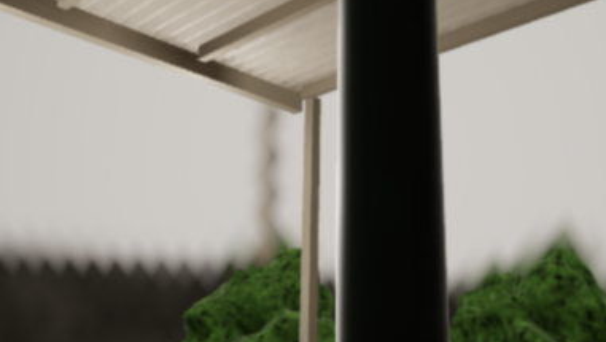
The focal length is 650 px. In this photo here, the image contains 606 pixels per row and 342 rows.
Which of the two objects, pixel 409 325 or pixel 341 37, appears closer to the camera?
pixel 409 325

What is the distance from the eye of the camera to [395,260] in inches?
8.91

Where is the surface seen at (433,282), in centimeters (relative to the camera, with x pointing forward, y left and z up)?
(22.9, -4.6, -4.0)

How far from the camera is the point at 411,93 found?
0.244m

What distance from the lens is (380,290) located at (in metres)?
0.225

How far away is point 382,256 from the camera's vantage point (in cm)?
22.7

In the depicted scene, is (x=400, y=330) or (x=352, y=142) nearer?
(x=400, y=330)

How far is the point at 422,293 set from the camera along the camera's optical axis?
22.5 cm

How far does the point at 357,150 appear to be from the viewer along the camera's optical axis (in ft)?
0.796

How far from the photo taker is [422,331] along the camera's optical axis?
221mm

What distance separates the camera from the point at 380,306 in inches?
8.79

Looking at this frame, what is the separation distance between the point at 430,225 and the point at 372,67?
2.51 inches

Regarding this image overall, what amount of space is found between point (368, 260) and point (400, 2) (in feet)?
0.334

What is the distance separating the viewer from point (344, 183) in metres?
0.245

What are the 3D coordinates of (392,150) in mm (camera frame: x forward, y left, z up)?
(237, -33, 8)

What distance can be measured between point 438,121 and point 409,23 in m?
0.040

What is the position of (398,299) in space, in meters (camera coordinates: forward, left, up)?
(0.223, -0.033, -0.044)

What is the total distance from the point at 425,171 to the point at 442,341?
0.061 metres

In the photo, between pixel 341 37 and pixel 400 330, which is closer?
pixel 400 330

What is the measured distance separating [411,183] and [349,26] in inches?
2.79

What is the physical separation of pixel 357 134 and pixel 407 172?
0.97 inches
